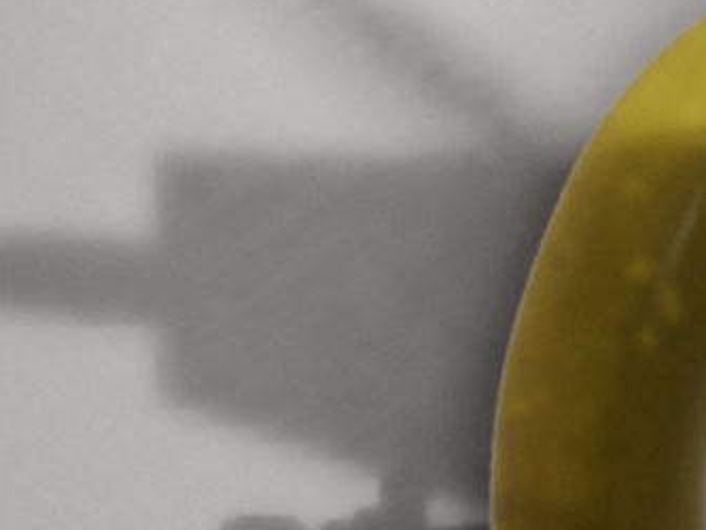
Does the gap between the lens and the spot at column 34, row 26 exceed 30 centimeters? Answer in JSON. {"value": false}
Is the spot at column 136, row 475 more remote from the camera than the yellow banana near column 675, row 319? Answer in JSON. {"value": true}
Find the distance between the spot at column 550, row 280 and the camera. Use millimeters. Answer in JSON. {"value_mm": 193}
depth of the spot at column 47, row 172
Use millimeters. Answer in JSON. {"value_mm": 220}
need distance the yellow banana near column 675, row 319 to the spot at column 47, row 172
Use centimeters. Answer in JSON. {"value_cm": 10.6}
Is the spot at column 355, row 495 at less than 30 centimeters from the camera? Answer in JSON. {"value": true}
